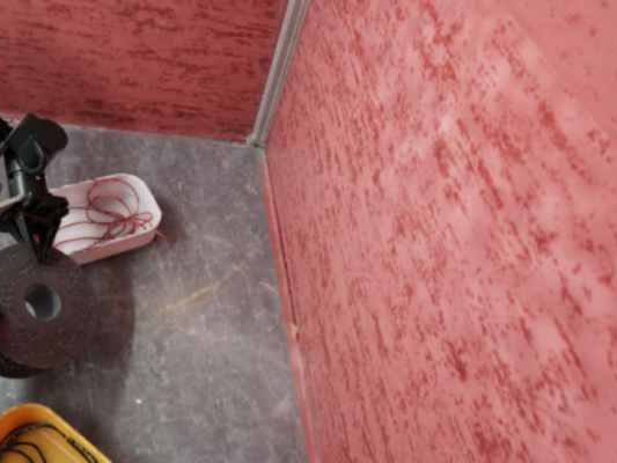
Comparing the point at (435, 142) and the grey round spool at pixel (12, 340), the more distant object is the grey round spool at pixel (12, 340).
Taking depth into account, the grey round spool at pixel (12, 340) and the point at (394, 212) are 21.9 in apart.
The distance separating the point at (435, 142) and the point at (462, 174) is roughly 2.5 in.
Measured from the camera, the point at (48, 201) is 30.0 in away.
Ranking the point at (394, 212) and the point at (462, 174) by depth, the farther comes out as the point at (394, 212).
